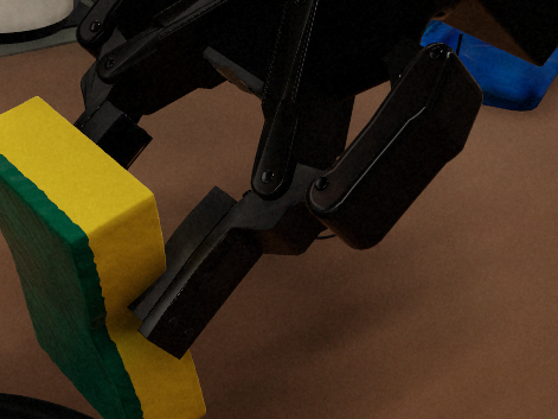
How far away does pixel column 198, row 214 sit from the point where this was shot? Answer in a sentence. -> Its depth is about 37.5 centimeters.
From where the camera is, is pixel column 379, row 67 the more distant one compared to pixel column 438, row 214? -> No.
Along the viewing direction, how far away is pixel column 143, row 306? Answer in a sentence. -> It's about 37.1 centimeters away.
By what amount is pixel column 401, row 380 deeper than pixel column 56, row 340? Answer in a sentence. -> I'd say 19.3 centimeters.
